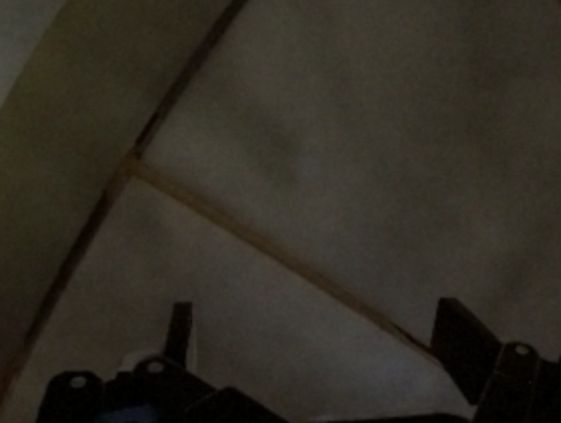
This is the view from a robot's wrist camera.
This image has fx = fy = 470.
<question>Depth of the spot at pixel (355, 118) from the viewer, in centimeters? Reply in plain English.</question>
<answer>The spot at pixel (355, 118) is at a depth of 18.5 centimeters.</answer>
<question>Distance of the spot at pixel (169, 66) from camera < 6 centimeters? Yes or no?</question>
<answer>No</answer>
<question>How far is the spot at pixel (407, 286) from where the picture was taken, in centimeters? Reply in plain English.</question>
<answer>The spot at pixel (407, 286) is at a depth of 21.8 centimeters.</answer>
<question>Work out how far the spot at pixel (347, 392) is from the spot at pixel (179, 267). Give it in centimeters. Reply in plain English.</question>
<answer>The spot at pixel (179, 267) lies at a distance from the spot at pixel (347, 392) of about 10.8 centimeters.</answer>
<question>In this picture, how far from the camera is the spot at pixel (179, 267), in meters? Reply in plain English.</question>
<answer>The spot at pixel (179, 267) appears at a camera distance of 0.168 meters.</answer>
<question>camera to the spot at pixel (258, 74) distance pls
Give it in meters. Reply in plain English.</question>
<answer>The range from the camera to the spot at pixel (258, 74) is 0.168 meters.</answer>
